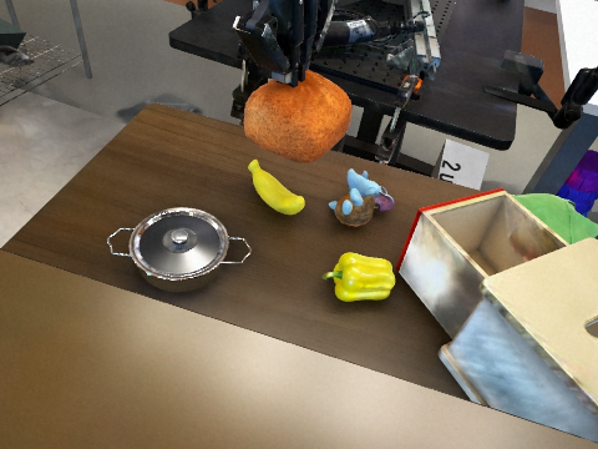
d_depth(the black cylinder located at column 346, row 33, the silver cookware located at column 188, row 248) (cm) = 31.4
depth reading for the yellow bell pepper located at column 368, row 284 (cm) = 46.5
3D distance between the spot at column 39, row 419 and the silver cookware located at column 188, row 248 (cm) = 23.6
